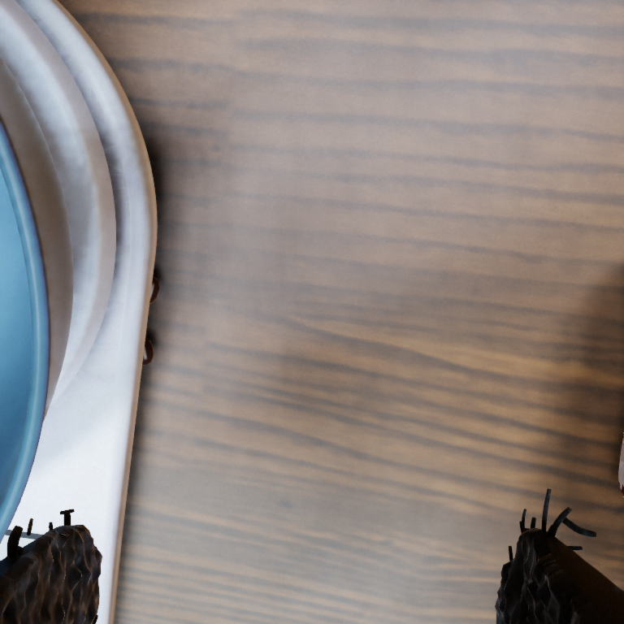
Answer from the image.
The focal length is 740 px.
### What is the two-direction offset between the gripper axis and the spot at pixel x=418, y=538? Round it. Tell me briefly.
Move the gripper 4 cm right and 10 cm down.

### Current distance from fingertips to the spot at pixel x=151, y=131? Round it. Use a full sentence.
The separation between the fingertips and the spot at pixel x=151, y=131 measures 15 cm.

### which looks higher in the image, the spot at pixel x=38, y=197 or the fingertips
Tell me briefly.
In the image, the spot at pixel x=38, y=197 appears higher than the fingertips.

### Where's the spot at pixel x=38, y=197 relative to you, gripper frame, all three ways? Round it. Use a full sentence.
The hand-frame displacement from the fingertips to the spot at pixel x=38, y=197 is 4 cm left, 4 cm up and 5 cm forward.

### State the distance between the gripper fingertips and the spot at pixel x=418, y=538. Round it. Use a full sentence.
Measured at the fingertips, my distance to the spot at pixel x=418, y=538 is 16 cm.

